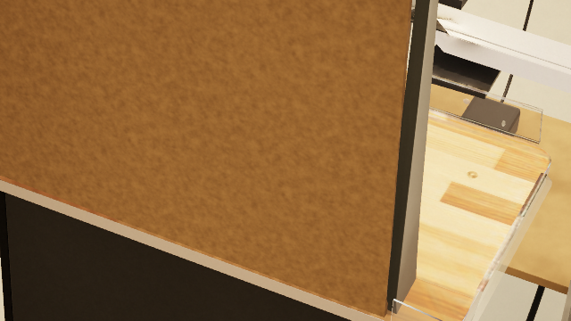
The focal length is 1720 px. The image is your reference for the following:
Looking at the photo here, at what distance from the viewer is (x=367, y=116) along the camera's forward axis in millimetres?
1175

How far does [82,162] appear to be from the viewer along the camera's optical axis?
132.7 centimetres

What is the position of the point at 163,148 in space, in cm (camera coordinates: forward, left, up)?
(127.9, 9.1, 0.9)

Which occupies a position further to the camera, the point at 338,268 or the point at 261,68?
the point at 338,268

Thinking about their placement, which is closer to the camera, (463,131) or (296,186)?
(296,186)

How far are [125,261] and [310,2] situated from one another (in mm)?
332

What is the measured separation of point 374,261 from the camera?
125.2 centimetres

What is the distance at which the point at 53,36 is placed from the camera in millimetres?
1262

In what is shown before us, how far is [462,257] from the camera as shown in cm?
133.7

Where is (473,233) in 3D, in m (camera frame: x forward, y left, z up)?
(1.360, -0.149, -0.058)

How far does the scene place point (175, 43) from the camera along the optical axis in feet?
3.977

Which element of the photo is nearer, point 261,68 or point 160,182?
point 261,68

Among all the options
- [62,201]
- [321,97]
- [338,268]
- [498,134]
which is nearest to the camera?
[321,97]

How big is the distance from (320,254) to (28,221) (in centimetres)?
26.7

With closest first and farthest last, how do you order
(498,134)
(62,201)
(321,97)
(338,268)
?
(321,97)
(338,268)
(62,201)
(498,134)

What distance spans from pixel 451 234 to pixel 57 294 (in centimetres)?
33.5

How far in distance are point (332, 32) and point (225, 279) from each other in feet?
0.887

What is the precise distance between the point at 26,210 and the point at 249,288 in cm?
20.1

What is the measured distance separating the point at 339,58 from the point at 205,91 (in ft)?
0.390

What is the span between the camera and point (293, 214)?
49.58 inches

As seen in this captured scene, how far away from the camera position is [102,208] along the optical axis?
134.8 centimetres

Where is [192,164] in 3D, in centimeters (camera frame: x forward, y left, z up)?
(127.5, 6.9, -0.3)

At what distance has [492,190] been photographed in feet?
4.596
